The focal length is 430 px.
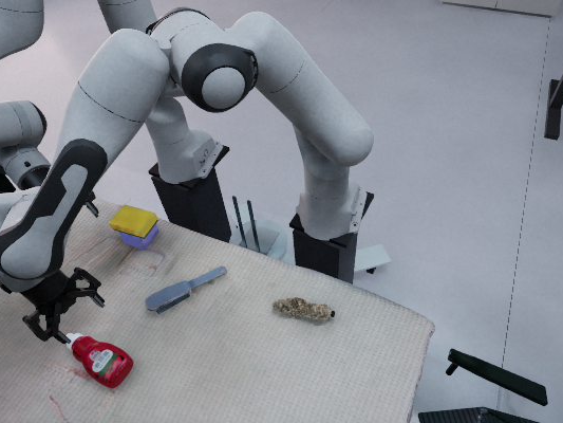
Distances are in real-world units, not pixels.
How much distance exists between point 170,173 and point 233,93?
2.316 feet

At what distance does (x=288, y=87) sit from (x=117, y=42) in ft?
0.917

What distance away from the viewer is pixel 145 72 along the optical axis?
622mm

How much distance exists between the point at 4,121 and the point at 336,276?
34.71 inches

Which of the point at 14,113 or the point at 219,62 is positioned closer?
the point at 219,62

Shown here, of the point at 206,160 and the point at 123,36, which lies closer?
the point at 123,36

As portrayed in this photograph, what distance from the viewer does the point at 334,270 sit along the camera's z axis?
1.198m

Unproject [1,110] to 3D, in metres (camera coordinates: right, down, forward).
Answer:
(-0.594, -0.215, 0.935)

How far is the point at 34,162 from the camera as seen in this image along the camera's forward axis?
1.003m

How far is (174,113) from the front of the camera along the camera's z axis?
1.170 meters

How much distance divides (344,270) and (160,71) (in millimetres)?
823

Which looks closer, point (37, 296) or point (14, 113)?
point (37, 296)

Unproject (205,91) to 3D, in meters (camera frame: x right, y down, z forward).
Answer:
(-0.109, -0.173, 0.621)

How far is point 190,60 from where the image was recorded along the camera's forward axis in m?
0.614

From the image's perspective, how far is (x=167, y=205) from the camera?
1.429 metres

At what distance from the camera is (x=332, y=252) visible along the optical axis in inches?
44.87

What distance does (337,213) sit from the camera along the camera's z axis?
3.513 ft
